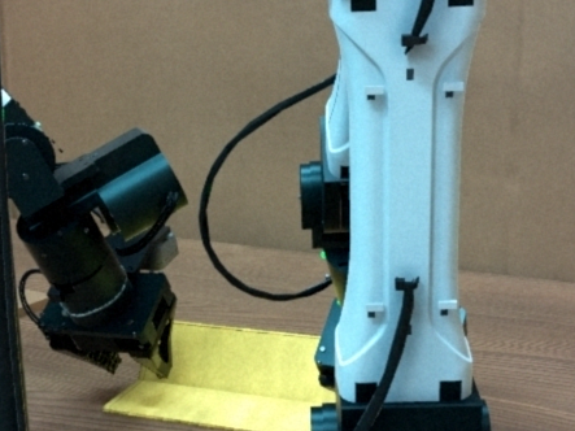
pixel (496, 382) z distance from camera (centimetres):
94.9
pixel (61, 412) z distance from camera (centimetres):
90.5
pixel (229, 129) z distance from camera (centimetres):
143.8
